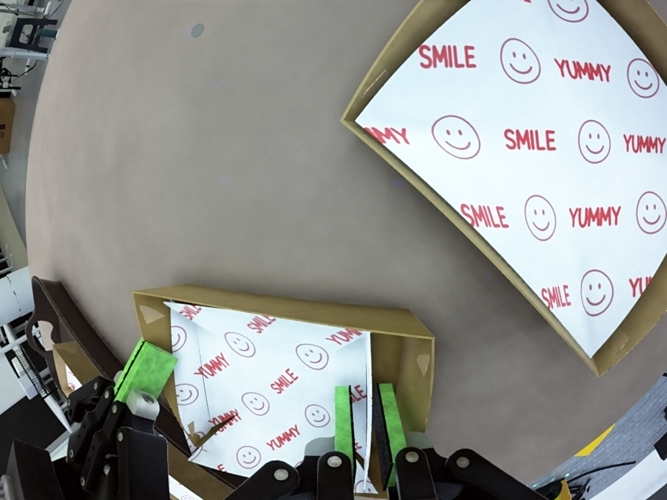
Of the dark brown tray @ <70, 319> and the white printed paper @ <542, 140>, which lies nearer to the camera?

white printed paper

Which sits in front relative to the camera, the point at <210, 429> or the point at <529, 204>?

point at <529, 204>

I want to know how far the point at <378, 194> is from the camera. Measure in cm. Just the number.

11.4

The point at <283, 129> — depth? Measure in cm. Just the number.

11.5

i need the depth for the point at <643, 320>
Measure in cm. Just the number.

6.7

